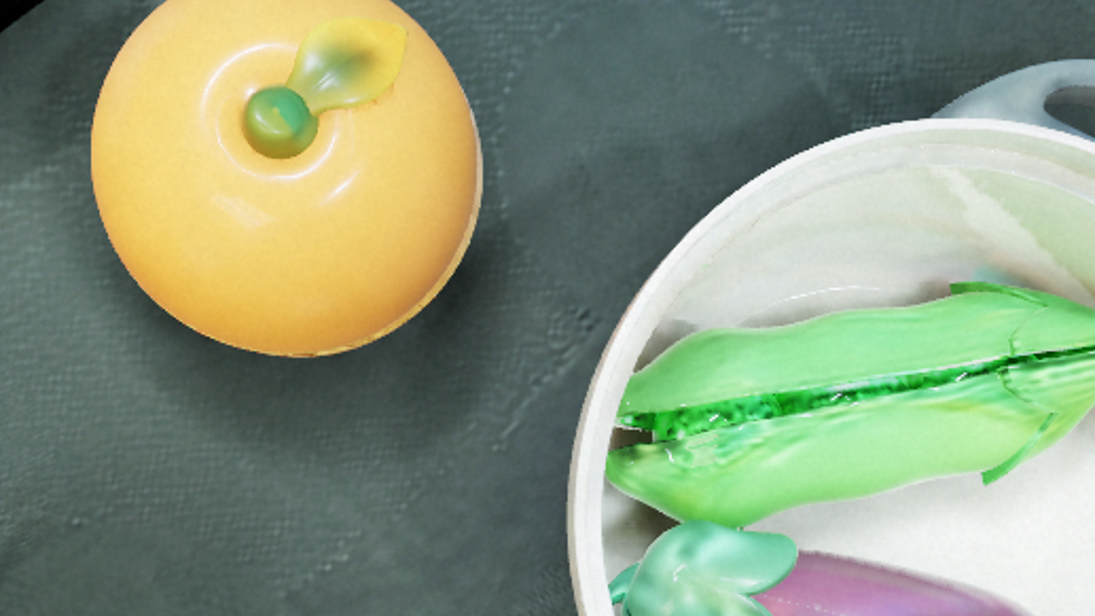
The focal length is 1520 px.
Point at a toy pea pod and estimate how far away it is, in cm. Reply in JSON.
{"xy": [1053, 331], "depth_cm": 25.0}
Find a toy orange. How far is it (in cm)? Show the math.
Location: (229, 191)
Endpoints: (91, 159), (476, 159)
Size in the image = 476 - 91 = 385 px
True size ≈ 5.7 cm
Distance = focal length · true size / size in the image = 1520 · 5.7 / 385 = 22.5 cm
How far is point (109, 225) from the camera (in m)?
0.228
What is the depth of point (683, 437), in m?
0.245
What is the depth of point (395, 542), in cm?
26.7
